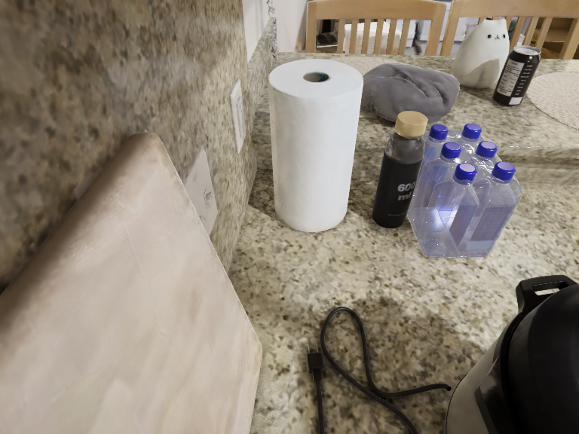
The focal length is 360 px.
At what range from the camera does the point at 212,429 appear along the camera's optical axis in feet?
1.172

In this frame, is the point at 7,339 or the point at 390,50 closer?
the point at 7,339

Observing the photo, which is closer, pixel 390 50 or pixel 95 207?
pixel 95 207

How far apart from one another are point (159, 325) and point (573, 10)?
5.450 ft

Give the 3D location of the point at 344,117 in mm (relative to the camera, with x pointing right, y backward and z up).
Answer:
(85, -563, 156)

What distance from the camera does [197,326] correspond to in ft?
1.120

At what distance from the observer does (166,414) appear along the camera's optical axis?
28.1 cm

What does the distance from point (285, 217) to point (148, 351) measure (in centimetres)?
48.0

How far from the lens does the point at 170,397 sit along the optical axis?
0.946 feet

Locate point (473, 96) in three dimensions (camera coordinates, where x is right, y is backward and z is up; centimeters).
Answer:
(45.9, -90.1, 30.2)

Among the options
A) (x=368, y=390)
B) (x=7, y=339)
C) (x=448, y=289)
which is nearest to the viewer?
(x=7, y=339)

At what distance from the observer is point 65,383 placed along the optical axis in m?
0.192

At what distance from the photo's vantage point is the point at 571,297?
1.049 feet

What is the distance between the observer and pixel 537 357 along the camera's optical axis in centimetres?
28.8

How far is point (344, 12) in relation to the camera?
1.272m

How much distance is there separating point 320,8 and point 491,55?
2.108ft

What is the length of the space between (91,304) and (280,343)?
382mm
